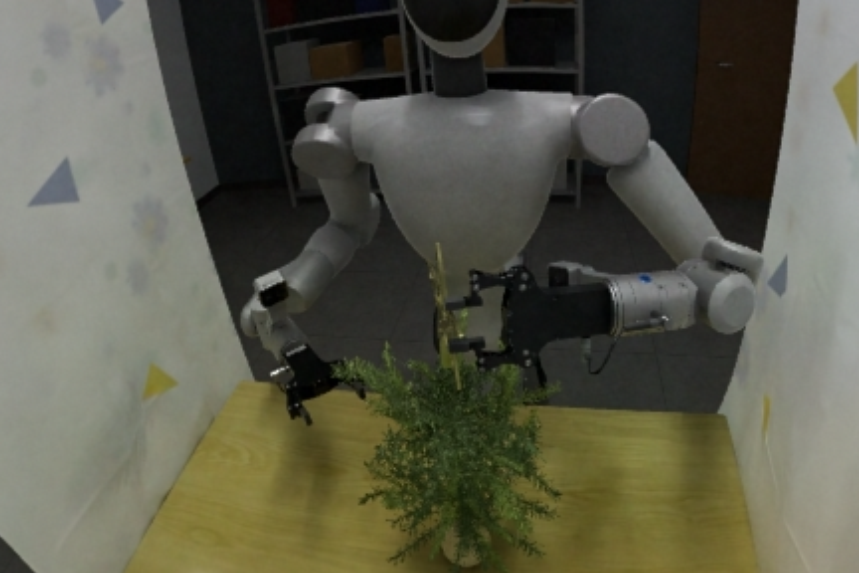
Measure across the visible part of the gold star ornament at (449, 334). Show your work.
Physical span ≈ 14.2 cm
Edges: (435, 242), (458, 389)
Span in pixels = √((458 − 435)² + (389 − 242)²) = 149 px
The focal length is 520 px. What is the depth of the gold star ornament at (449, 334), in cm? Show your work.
Distance from the camera = focal length × physical span ÷ span in pixels = 520 × 14.2 ÷ 149 = 49.6 cm
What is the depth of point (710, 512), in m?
0.718
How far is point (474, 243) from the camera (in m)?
0.767
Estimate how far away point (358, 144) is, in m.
0.750
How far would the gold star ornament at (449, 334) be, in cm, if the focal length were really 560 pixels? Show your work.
Distance from the camera = focal length × physical span ÷ span in pixels = 560 × 14.2 ÷ 149 = 53.4 cm
